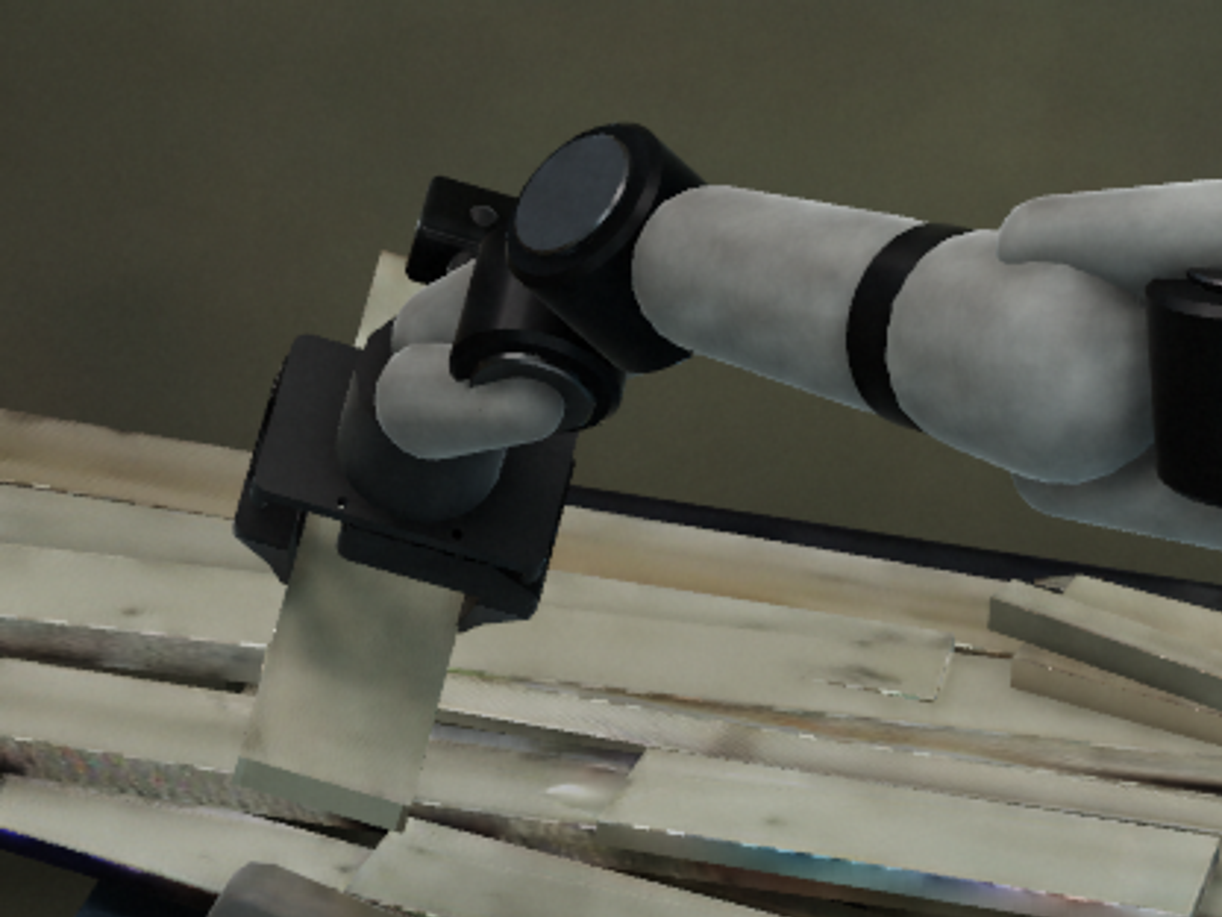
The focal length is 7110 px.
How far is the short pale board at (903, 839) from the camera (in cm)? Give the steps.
True size: about 24.4 cm
Opposite edges: (615, 793), (1207, 889)
Apparent size = sqrt((1207 - 615)^2 + (889 - 793)^2) = 600 px
Depth = focal length * true size / apparent size = 7110 * 24.4 / 600 = 289.1 cm
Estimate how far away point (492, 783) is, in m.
2.897
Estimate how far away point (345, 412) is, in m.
2.394
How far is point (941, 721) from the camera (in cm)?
295.5
